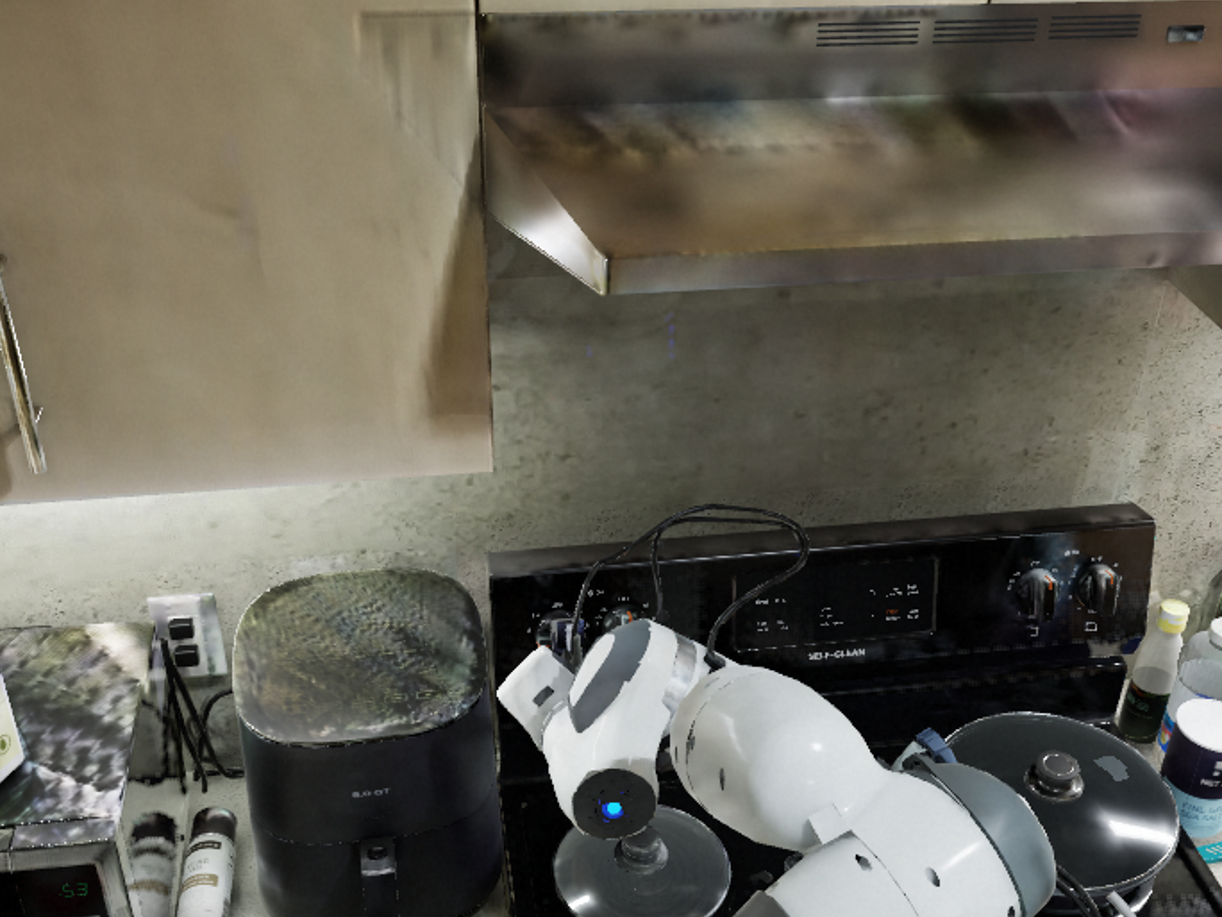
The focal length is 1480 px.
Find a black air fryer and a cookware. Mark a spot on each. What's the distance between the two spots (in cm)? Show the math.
Black air fryer: at (408, 801), depth: about 147.4 cm
Cookware: at (686, 867), depth: about 155.7 cm
Difference in the image plane: about 29.3 cm
Depth difference = 155.7 - 147.4 = 8.3 cm
Straight-line distance = sqrt(difference in the image plane^2 + depth difference^2) = sqrt(29.3^2 + 8.3^2) = 30.5 cm
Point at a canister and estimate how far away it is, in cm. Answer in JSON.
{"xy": [1201, 739], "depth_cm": 167.1}
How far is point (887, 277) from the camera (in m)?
1.06
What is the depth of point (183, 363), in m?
1.16
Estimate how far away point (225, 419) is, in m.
1.20
